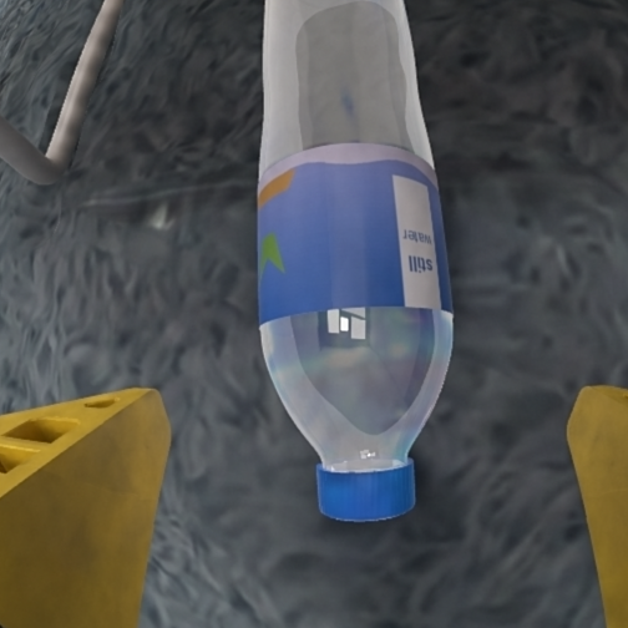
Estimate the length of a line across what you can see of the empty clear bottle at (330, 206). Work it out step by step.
True span ≈ 5.3 cm
Endpoints: (258, 210), (439, 202)
Span in pixels = √((439 − 258)² + (210 − 202)²) = 181 px
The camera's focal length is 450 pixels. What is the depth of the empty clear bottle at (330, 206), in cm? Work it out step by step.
Depth = focal length × true span ÷ span in pixels = 450 × 5.3 ÷ 181 = 13.2 cm
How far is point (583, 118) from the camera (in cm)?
14.7
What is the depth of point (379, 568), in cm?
14.3
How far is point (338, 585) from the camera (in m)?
0.14
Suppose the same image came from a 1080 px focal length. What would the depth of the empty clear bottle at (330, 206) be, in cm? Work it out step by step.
Depth = focal length × true span ÷ span in pixels = 1080 × 5.3 ÷ 181 = 31.6 cm
